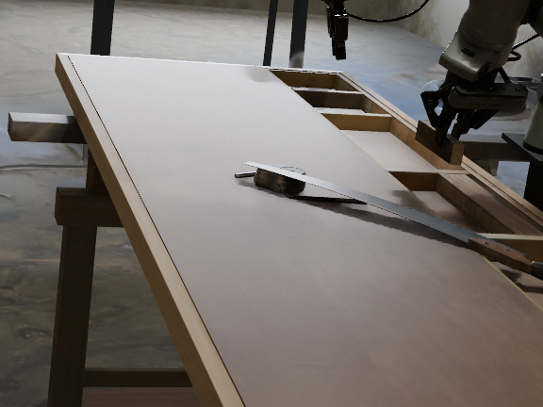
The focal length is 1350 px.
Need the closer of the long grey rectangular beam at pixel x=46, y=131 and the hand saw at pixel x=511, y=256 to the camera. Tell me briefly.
the hand saw
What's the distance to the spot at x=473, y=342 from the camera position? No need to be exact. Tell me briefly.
The spot at x=473, y=342 sits about 1.6 m away.
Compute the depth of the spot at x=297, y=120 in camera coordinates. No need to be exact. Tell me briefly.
Somewhere near 2.7 m.
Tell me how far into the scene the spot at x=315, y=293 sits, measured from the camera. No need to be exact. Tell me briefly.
Its depth is about 1.7 m.
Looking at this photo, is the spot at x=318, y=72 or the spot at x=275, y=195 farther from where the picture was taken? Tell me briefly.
The farther one is the spot at x=318, y=72.
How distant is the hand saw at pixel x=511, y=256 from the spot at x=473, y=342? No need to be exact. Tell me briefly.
roughly 0.4 m
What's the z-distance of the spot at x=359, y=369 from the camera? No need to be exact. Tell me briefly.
1.5 m.
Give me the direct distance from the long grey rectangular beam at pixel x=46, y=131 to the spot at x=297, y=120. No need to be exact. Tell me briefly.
About 0.5 m apart.
